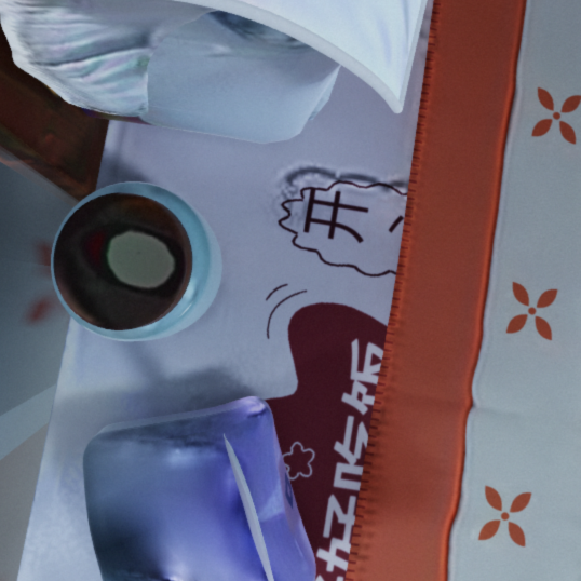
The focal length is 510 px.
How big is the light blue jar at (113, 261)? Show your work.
Physical size ≈ 11.5 cm
Endpoints: (51, 261), (222, 261)
Size in the image = 222 − 51 = 171 px
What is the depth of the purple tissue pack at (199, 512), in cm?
37.0
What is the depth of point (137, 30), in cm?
22.9
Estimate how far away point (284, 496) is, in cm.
38.5
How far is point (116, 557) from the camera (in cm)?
35.8
